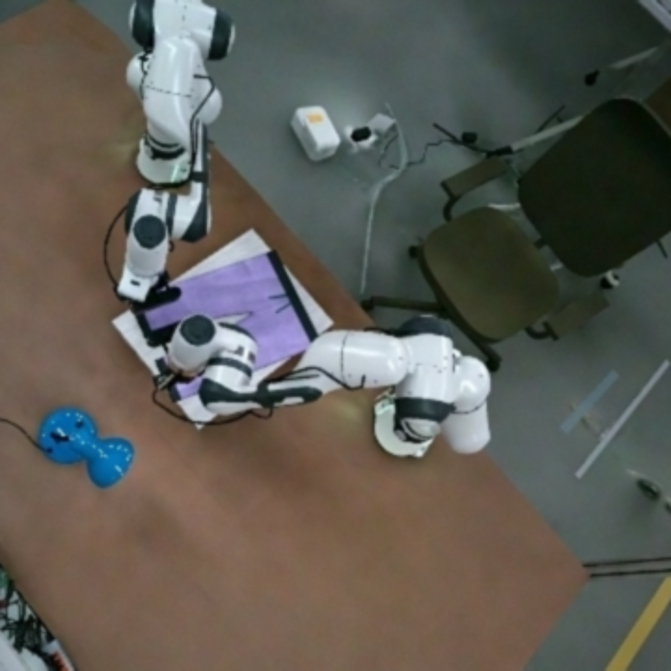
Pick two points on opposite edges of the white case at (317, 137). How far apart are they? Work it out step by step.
True span: about 24.2 cm
Edge pixels: (303, 108), (327, 156)
Span in the image = sqrt((327 - 303)^2 + (156 - 108)^2) = 54 px
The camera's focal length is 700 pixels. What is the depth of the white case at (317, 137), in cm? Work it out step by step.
Depth = focal length * true span / span in the image = 700 * 24.2 / 54 = 313.7 cm
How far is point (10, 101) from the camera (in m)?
2.094
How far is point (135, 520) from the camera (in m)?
1.750
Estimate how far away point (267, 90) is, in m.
3.248
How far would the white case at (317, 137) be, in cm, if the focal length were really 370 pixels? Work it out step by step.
Depth = focal length * true span / span in the image = 370 * 24.2 / 54 = 165.8 cm
